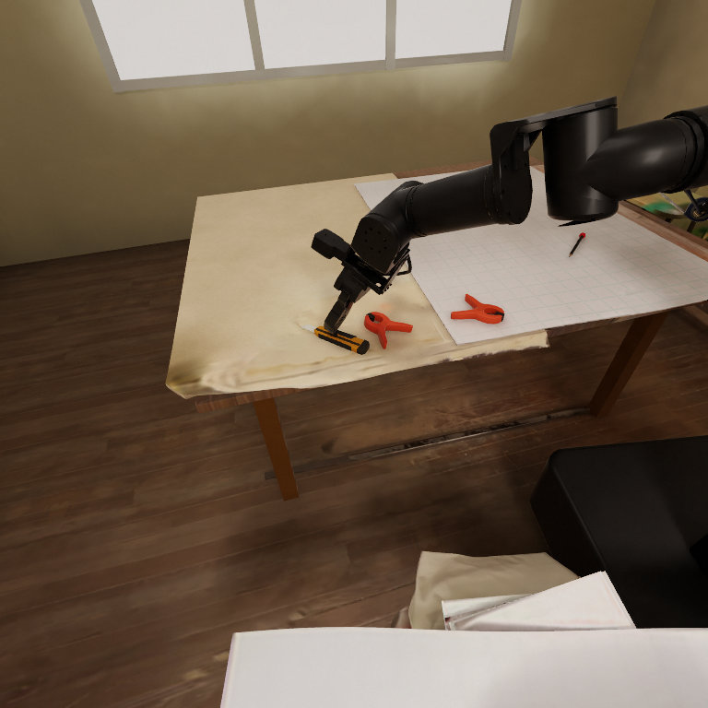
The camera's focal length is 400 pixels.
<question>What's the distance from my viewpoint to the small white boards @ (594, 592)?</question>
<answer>667 millimeters</answer>
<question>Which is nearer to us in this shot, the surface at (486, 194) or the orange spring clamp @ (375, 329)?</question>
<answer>the surface at (486, 194)</answer>
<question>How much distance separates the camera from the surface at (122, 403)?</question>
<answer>1807 millimeters</answer>
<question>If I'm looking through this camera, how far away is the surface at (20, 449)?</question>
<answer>1638 millimeters</answer>
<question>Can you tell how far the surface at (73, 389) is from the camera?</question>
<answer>1891 millimeters</answer>
